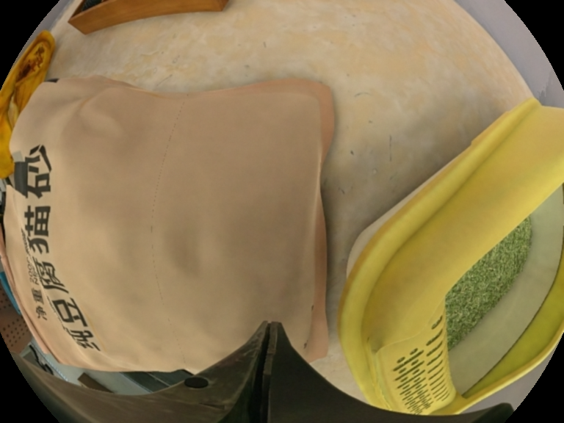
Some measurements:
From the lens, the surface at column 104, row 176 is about 7.5 cm away.
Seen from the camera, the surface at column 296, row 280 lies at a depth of 12.8 cm.
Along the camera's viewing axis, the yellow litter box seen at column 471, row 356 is 14.8 cm out.
